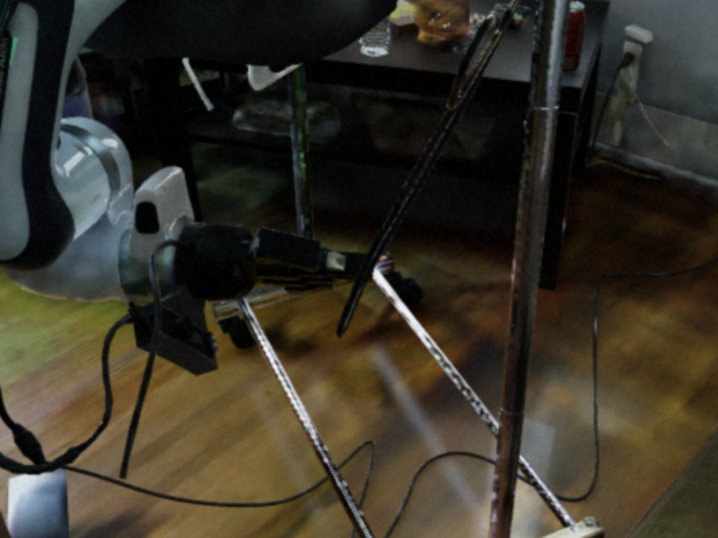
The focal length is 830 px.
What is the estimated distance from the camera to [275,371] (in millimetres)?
1385

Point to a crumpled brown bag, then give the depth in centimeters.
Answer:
(439,18), 164.8 centimeters

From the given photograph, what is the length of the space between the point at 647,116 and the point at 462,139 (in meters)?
0.547

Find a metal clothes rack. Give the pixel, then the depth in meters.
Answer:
(536,162), 0.720 meters

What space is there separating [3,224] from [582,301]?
1.273 metres

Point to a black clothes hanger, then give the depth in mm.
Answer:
(388, 235), 778 mm

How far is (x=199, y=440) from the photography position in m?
1.414

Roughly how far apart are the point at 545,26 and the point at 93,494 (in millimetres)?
1031

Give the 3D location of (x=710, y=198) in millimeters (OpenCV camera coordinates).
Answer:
(876, -175, 2037)

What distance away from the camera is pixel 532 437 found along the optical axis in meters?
1.400

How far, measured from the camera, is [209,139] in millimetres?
1897

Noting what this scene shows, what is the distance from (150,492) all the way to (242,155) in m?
1.235

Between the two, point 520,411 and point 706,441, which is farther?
point 520,411

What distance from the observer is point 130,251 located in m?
0.779

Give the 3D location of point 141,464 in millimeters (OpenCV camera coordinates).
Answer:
(-352, 317, 1373)

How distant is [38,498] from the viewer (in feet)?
3.887

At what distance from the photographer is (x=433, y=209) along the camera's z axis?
202.0 cm

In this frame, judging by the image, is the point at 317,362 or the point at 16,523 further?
the point at 317,362

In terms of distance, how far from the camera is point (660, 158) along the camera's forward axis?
6.913ft

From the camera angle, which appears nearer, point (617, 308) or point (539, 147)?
point (539, 147)
